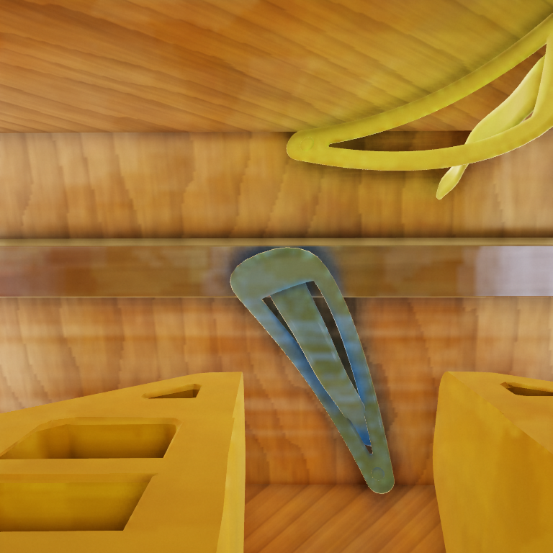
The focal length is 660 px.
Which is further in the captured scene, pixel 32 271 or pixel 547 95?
pixel 32 271

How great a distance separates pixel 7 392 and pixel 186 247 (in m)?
0.04

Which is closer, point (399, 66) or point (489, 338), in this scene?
point (399, 66)

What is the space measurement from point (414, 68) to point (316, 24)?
0.048 ft

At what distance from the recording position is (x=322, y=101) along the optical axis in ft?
0.27

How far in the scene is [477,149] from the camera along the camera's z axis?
6.9 centimetres

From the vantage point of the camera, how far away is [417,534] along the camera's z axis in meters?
0.11

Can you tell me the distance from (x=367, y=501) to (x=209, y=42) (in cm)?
7.7

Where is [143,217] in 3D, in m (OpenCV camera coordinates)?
(-0.020, -0.009, 0.097)

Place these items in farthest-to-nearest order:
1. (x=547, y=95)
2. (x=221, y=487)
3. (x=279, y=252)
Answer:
1. (x=279, y=252)
2. (x=547, y=95)
3. (x=221, y=487)

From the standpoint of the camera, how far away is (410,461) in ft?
0.36

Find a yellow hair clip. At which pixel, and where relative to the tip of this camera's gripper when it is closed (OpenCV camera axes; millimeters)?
(303, 144), offset (-4, -33, 14)

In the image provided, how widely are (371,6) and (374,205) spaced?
0.04 metres

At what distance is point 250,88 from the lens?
0.08 metres

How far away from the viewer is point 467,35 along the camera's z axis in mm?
68

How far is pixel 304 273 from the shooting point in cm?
9.2

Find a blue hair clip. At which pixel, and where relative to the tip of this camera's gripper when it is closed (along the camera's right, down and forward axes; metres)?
(279, 281), offset (-0.007, -0.014, 0.017)

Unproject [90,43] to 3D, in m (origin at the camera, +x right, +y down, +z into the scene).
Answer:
(-0.020, -0.025, 0.070)

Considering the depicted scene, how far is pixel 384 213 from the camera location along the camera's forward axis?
0.10 metres
